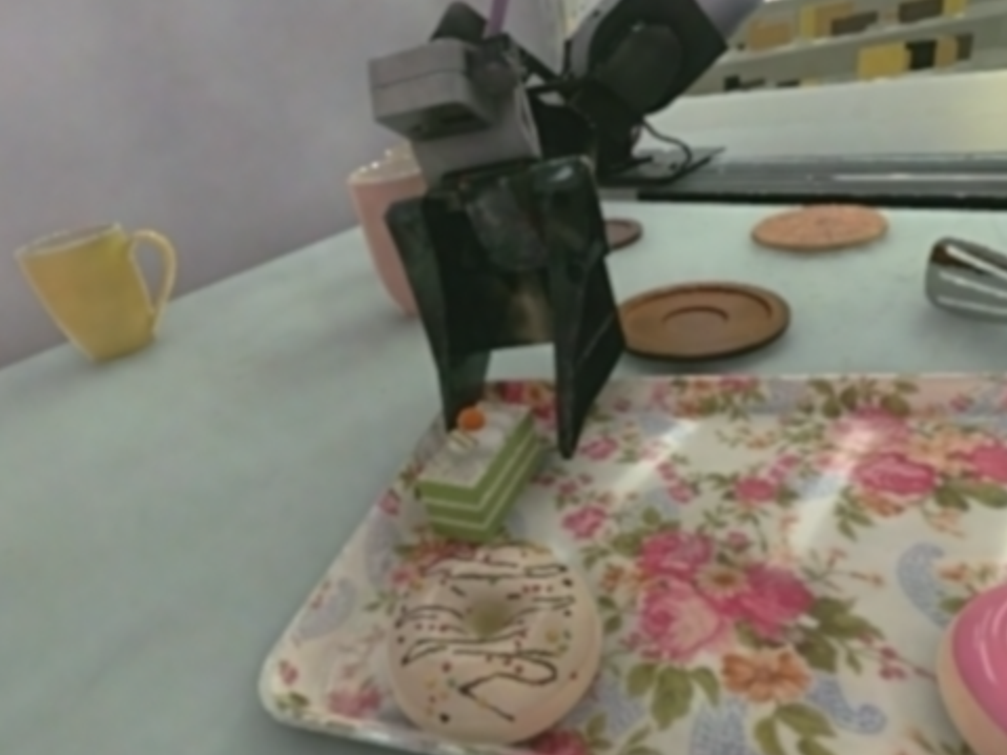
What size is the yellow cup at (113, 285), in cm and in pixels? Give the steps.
Actual size ~ 10.9 cm
Endpoints: (48, 312), (174, 262)
Size in the image = sqrt((174 - 48)**2 + (312 - 262)**2) = 136 px
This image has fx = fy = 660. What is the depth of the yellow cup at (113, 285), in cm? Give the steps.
Distance = focal length * actual size / size in the image = 660 * 10.9 / 136 = 52.9 cm
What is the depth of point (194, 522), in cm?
34.2
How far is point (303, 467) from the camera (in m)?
0.37
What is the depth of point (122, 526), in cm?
35.1
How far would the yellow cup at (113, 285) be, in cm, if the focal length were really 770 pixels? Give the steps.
Distance = focal length * actual size / size in the image = 770 * 10.9 / 136 = 61.7 cm
